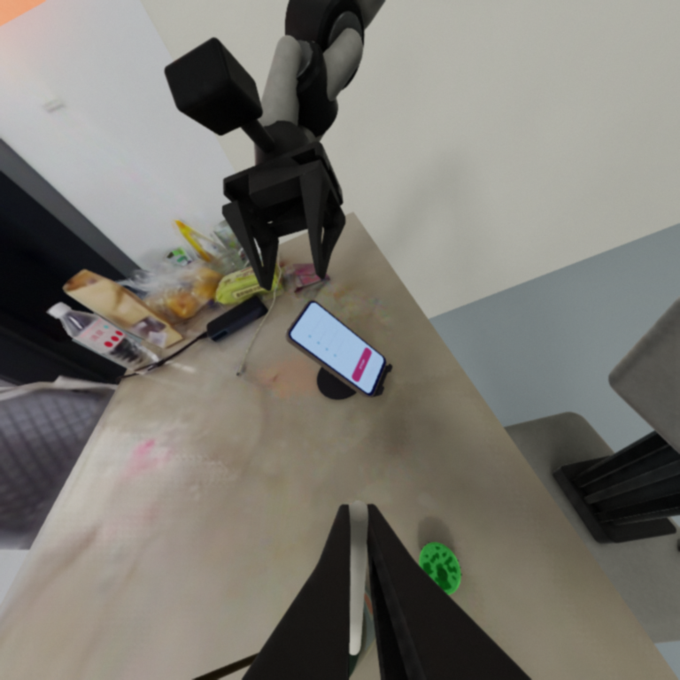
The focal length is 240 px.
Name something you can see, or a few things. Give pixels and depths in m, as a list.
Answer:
- plastic bag [181, 295]: 0.731 m
- black rectangular box [249, 312]: 0.648 m
- phone [320, 339]: 0.358 m
- translucent container [215, 258]: 0.858 m
- clear water bottle [72, 322]: 0.532 m
- brown paper bag [109, 295]: 0.591 m

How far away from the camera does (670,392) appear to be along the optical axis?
21.9 cm

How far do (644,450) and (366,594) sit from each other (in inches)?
19.39

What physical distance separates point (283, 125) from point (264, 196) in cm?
7.1

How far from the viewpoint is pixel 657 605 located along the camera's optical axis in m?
0.509

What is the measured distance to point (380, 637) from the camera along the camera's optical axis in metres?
0.065

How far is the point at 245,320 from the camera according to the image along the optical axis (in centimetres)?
64.9

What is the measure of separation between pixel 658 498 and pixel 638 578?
13.42 inches

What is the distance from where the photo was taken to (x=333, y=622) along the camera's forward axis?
1.69 inches

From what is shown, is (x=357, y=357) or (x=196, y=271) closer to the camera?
(x=357, y=357)

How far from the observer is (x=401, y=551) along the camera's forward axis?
0.205ft

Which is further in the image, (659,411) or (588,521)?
(588,521)

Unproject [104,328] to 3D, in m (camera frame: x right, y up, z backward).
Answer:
(-0.558, 0.026, -0.573)

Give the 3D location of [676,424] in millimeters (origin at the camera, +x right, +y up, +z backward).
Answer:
(310, -78, -223)

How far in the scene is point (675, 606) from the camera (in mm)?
502

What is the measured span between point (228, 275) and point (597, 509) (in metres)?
1.114

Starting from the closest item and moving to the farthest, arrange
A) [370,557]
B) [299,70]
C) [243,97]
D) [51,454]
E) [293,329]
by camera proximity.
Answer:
[370,557] → [243,97] → [299,70] → [293,329] → [51,454]

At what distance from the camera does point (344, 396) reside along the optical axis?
0.421 metres
